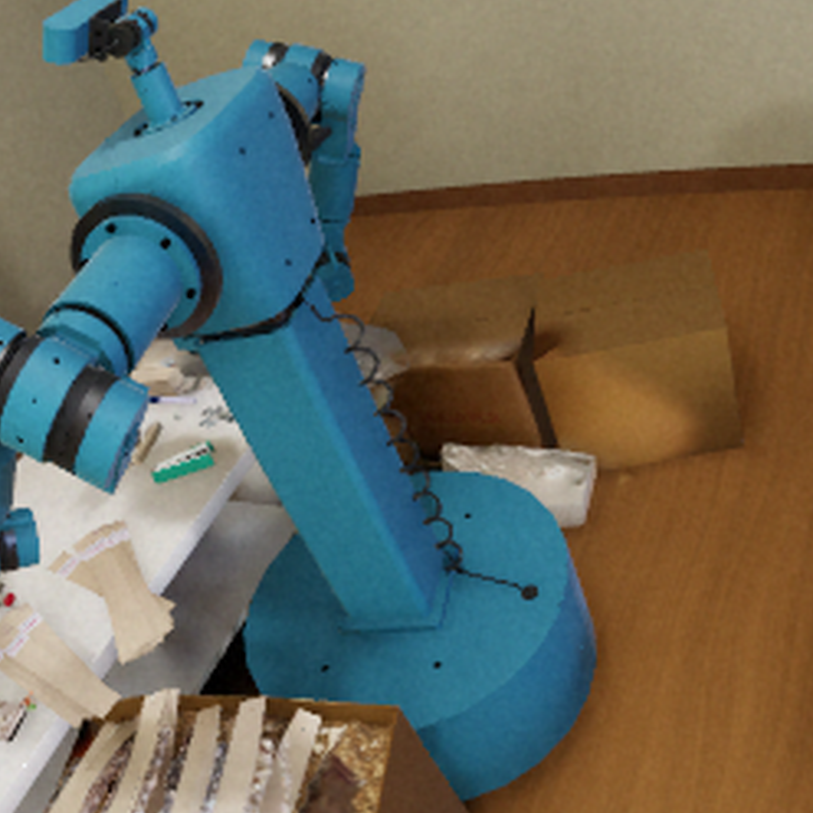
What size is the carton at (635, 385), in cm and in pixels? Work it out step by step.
Actual size ≈ 42.4 cm
Endpoints: (615, 265), (649, 461)
Size in the image = √((649 − 615)² + (461 − 265)²) = 199 px
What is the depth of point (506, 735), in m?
1.345
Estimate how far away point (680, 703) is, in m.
1.493
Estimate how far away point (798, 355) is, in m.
2.113
